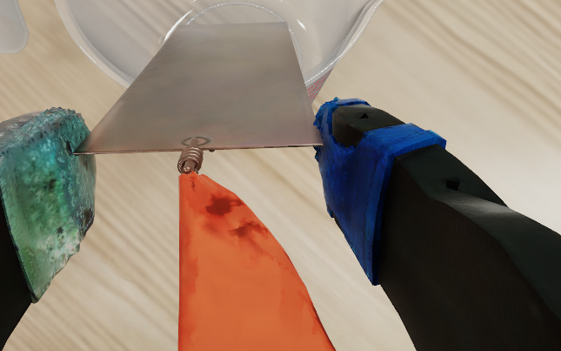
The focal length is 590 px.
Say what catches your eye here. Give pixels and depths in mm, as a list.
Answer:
- metal sheet [252, 81]: 151 mm

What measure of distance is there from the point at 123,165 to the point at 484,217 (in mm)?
195

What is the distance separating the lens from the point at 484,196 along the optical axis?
82 millimetres

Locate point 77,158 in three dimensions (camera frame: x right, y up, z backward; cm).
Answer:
(-3.6, 0.3, -10.5)

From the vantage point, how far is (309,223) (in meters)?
0.241

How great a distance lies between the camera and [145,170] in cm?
24.4

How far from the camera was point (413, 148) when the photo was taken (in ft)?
0.294

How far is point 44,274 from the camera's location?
0.105m

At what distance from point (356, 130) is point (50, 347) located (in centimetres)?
18.4

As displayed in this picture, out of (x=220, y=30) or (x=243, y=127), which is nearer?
(x=243, y=127)

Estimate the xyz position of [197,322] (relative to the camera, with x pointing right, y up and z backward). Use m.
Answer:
(-0.010, -0.017, -0.069)

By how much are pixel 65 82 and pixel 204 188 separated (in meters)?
0.184

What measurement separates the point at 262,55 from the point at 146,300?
0.365 feet

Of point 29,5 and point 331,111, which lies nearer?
point 331,111

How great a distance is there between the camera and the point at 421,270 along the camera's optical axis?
89 mm

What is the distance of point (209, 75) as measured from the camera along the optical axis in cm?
15.9

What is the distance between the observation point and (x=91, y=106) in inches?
9.82

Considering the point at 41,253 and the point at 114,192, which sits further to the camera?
the point at 114,192
